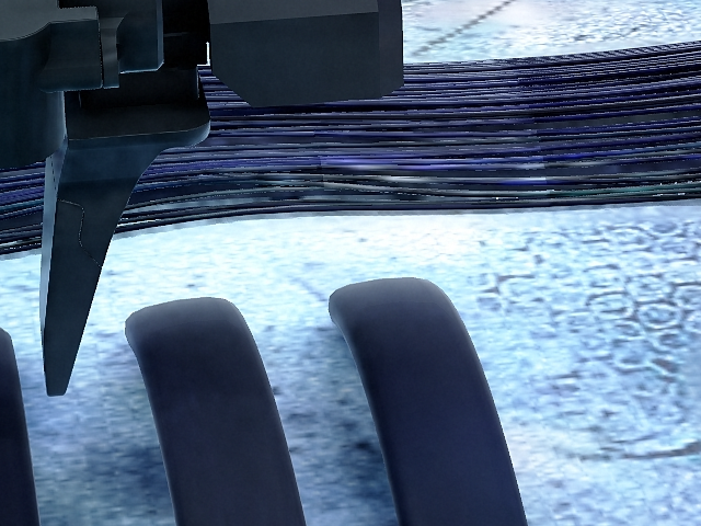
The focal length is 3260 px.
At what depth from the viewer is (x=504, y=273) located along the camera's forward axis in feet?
2.50

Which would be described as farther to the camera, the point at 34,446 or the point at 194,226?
the point at 194,226

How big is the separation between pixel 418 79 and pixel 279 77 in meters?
0.17

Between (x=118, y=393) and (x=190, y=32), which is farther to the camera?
(x=118, y=393)

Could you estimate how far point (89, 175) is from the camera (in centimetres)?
65.9

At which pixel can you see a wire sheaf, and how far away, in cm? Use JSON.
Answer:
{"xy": [280, 156], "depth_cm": 78.9}

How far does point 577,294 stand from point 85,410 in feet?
0.39

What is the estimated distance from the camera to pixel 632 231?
0.78 metres

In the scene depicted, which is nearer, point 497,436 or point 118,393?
point 497,436

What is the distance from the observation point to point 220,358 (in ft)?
2.24

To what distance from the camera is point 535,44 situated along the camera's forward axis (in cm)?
85.4

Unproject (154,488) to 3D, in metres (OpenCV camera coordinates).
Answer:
(-0.041, 0.048, 0.690)

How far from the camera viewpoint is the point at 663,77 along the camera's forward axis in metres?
0.81

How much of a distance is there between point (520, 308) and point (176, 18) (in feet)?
0.42

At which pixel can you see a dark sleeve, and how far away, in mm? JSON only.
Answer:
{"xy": [433, 455], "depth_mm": 654}

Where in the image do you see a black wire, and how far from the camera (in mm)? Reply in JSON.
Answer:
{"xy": [472, 114], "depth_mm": 797}

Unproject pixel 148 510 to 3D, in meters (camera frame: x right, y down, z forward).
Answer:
(-0.042, 0.052, 0.683)

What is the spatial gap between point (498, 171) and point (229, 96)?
7.0 centimetres

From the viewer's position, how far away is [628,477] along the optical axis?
693 millimetres

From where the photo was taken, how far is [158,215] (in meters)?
0.78
